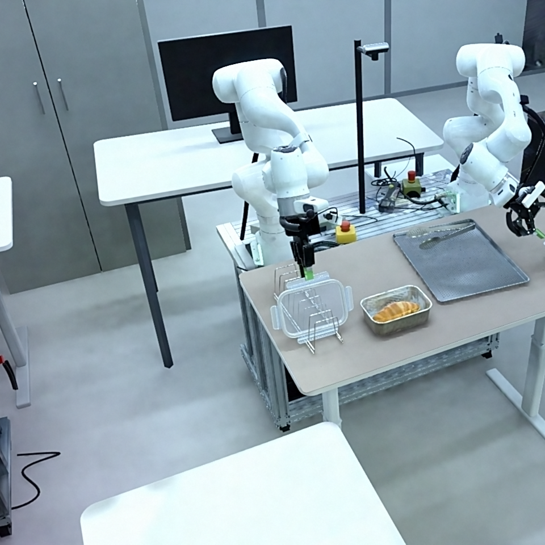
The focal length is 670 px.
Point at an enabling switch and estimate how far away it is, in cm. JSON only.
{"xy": [392, 197], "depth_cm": 276.7}
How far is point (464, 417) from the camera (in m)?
2.76
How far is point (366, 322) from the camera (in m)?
1.95
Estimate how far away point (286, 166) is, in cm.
173.3
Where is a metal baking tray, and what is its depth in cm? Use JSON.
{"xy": [489, 243], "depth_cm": 227.5}
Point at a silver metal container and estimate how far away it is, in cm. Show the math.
Pixel: (412, 293)
Edges: (365, 319), (429, 300)
Size in pixels = sqrt((429 - 365)^2 + (319 - 300)^2) = 67 px
Physical size: about 19.5 cm
Depth = focal length * physical size / size in pixels = 670 * 19.5 / 67 = 195.0 cm
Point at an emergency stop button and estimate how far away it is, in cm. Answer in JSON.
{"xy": [408, 185], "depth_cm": 281.2}
